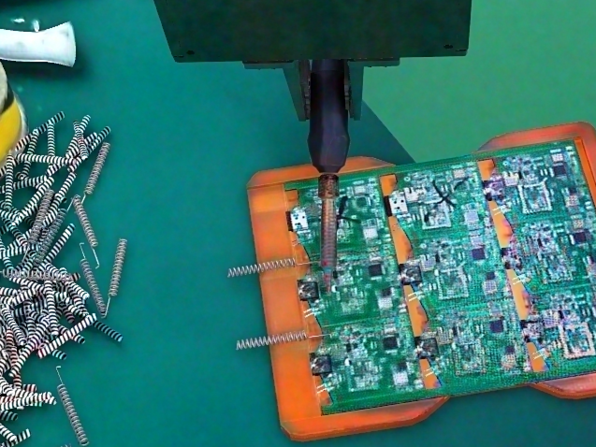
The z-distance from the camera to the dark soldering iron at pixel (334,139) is 0.77 m.
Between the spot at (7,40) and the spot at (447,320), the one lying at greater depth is the spot at (7,40).
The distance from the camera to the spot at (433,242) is 0.82 m.
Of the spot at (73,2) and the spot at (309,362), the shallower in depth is the spot at (309,362).
